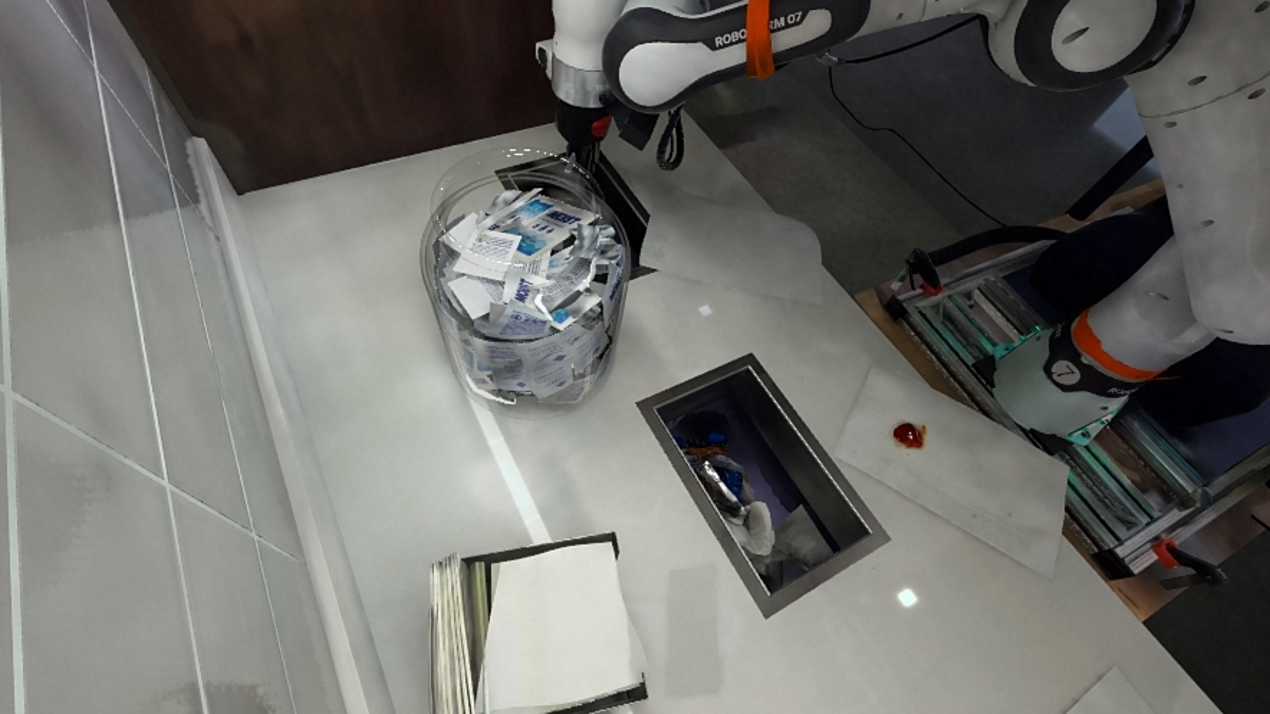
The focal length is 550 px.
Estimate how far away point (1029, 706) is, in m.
0.57
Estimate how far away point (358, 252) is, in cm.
78.5
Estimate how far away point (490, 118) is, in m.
0.91
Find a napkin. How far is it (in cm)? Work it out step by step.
Pixel: (546, 650)
Endpoints: (485, 644), (626, 611)
Span in the image = √((626 - 485)² + (644 - 611)²) = 145 px
Physical span ≈ 12.0 cm
Distance = focal length × physical span / span in the image = 550 × 12.0 / 145 = 45.5 cm
